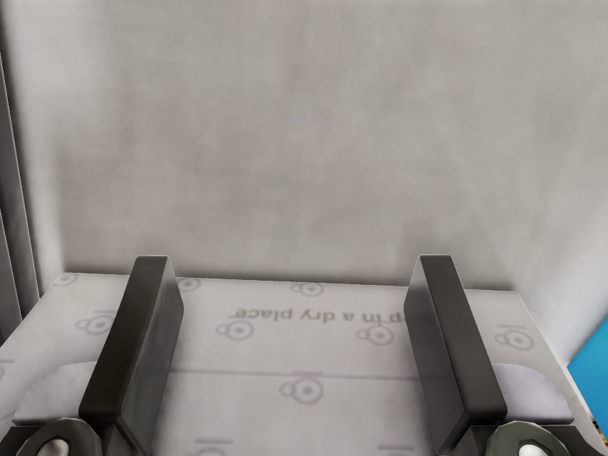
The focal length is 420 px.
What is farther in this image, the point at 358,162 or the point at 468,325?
the point at 358,162

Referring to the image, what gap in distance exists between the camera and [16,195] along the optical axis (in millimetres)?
110

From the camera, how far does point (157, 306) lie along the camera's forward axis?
8.6 centimetres

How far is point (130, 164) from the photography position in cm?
11.1

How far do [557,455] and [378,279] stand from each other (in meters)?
0.074

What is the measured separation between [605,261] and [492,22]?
0.083 meters

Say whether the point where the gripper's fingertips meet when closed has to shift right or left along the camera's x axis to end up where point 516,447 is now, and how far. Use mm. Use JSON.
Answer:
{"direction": "right", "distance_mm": 34}

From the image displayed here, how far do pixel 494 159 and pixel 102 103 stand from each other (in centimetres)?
10.0

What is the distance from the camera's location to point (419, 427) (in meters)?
0.093

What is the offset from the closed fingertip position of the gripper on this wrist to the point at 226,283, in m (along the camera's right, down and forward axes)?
(-0.022, 0.007, 0.023)

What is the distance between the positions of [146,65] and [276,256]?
63 millimetres

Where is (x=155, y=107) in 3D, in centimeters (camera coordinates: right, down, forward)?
(-3.7, -3.0, 10.2)

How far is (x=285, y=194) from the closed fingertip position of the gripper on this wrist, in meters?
0.022

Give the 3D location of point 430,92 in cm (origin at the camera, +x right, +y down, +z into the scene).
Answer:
(3.0, -3.2, 10.0)

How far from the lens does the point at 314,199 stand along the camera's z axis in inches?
4.61

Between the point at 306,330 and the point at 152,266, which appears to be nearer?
the point at 152,266

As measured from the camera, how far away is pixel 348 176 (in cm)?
11.3

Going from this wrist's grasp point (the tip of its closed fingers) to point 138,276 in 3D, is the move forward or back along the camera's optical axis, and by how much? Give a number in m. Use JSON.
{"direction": "back", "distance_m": 0.018}

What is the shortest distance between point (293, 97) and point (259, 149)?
0.054 feet

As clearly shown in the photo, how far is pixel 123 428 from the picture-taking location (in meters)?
0.072

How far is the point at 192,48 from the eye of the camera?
0.311 ft

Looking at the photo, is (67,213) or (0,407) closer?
(0,407)

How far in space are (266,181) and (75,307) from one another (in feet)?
0.215

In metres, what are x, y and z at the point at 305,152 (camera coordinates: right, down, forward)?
(0.000, -0.020, 0.109)

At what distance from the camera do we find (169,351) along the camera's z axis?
0.313ft
